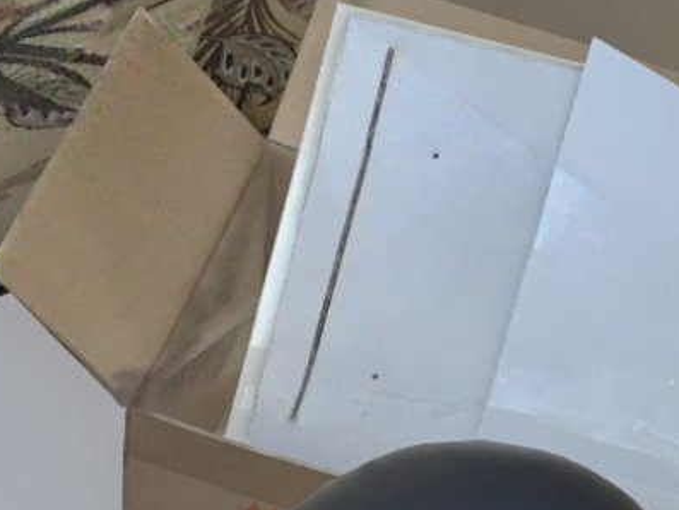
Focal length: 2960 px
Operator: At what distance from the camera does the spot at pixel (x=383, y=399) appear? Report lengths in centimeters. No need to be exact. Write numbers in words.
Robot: Two hundred three centimetres
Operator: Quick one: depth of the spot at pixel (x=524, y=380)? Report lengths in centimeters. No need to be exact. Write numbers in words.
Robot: Two hundred three centimetres
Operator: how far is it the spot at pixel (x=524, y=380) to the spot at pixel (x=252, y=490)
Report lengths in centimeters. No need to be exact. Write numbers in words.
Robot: Twenty-two centimetres
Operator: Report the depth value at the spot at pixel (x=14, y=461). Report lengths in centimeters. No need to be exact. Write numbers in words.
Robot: Two hundred sixteen centimetres
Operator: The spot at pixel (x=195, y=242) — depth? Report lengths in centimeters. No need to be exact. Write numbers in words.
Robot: Two hundred centimetres
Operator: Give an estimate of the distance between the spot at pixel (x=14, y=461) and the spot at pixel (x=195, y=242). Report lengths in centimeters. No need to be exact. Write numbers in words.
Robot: Twenty-six centimetres
